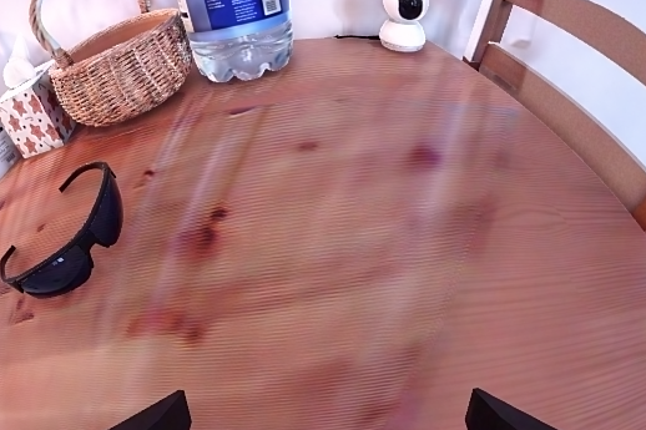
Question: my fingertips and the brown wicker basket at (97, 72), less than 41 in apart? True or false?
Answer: True

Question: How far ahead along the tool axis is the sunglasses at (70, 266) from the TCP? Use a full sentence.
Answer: Along the gripper's pointing direction, the sunglasses at (70, 266) lies ahead of the fingertips by 14.6 cm.

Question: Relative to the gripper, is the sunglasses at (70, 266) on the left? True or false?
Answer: True

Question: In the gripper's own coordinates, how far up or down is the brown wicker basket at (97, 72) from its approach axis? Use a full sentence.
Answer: The gripper's vertical error to the brown wicker basket at (97, 72), expressed in its own frame, is 19.9 cm up.

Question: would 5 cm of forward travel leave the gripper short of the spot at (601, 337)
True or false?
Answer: True

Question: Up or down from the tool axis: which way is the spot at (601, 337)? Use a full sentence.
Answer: In the tool frame, the vertical direction toward the spot at (601, 337) is down.

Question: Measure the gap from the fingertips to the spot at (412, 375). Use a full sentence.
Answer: Distance from the claw tips to the spot at (412, 375) is estimated at 13.4 cm.

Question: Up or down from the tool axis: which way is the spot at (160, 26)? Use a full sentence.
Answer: In the gripper's own frame, pointing straight at the spot at (160, 26) requires the gripper to move up.

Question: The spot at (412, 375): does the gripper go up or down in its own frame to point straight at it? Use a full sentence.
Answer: In the gripper frame, pointing straight at the spot at (412, 375) requires the gripper to move down.

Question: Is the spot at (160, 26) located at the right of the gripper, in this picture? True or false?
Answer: False

